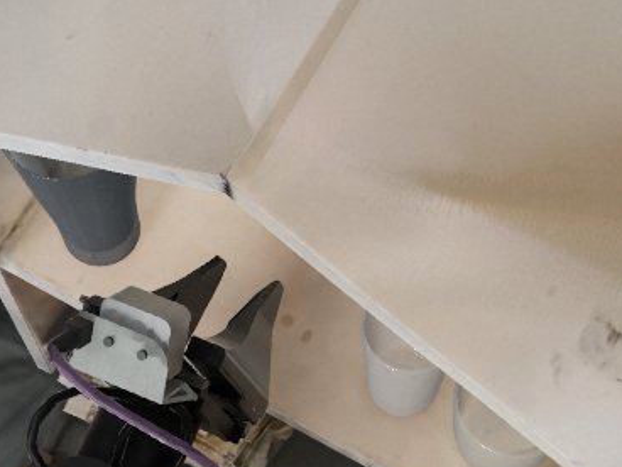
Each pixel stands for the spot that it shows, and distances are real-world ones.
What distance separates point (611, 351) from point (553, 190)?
8.9cm

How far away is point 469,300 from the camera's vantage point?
0.788 meters

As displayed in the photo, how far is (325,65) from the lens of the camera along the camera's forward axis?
0.748 m

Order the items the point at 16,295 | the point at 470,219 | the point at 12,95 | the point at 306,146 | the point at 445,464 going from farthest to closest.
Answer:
the point at 16,295, the point at 445,464, the point at 12,95, the point at 470,219, the point at 306,146

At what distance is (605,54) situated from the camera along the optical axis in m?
0.838

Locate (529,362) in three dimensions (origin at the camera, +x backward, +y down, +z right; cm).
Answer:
(-80.7, 6.4, 10.8)

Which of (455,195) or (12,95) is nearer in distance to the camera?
(455,195)

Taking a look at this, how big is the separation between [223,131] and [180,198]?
38.4 centimetres

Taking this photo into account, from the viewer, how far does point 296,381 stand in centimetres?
106.8

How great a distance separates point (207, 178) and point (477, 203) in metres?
0.141

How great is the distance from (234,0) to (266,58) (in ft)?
0.184

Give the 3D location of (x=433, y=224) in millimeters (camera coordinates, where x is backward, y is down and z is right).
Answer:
(-778, -4, 58)

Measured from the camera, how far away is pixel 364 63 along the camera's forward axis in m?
0.759

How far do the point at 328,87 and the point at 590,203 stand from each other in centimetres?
16.5

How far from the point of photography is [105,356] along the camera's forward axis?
2.773 feet

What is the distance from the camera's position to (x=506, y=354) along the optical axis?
799mm

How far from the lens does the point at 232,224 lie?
1112mm

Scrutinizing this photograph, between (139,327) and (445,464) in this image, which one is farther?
(445,464)

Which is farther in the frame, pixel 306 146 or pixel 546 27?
pixel 546 27

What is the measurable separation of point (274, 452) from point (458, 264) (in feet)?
1.908

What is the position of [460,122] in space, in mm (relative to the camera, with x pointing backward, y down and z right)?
(-787, -53, 72)

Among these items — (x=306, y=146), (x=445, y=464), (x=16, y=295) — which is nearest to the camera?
(x=306, y=146)

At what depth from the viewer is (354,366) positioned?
1072 mm
